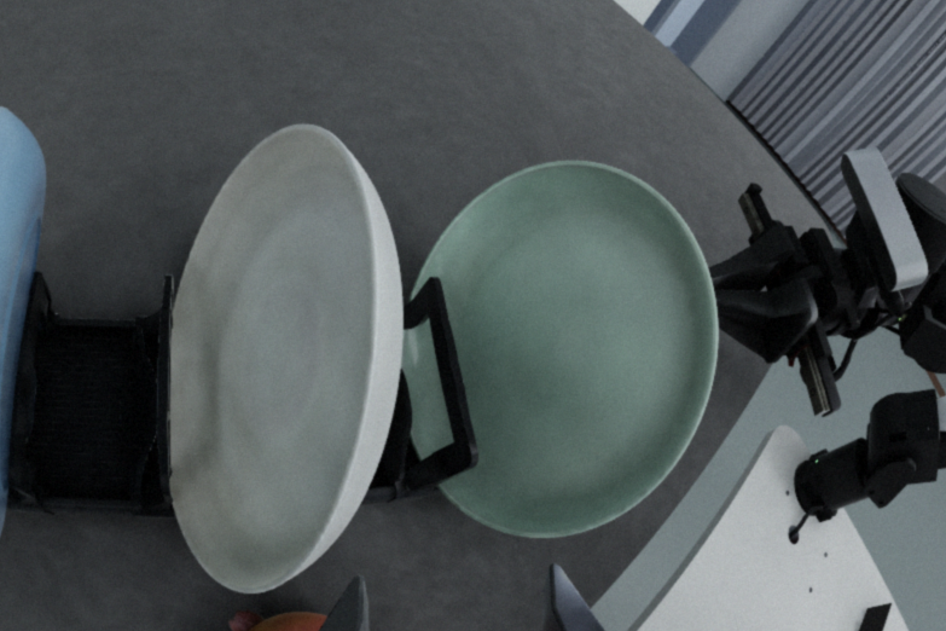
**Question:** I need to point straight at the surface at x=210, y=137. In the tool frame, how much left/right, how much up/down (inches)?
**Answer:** left: 7.4 inches; up: 2.7 inches

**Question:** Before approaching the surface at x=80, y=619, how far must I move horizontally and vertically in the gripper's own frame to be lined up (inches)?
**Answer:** left: 7.6 inches; down: 5.1 inches

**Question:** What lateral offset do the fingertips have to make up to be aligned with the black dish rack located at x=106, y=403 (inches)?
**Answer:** left: 7.6 inches

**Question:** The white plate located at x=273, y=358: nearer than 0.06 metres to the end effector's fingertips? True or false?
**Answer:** false

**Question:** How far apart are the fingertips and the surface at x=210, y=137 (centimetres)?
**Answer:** approximately 38.3 centimetres

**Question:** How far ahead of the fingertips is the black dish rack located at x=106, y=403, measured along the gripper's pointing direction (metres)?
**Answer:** approximately 0.135 metres

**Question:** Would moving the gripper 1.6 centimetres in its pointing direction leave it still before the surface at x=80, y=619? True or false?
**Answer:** true

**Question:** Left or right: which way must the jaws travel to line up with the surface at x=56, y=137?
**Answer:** left

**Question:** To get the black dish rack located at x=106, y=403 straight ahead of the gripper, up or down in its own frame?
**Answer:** down

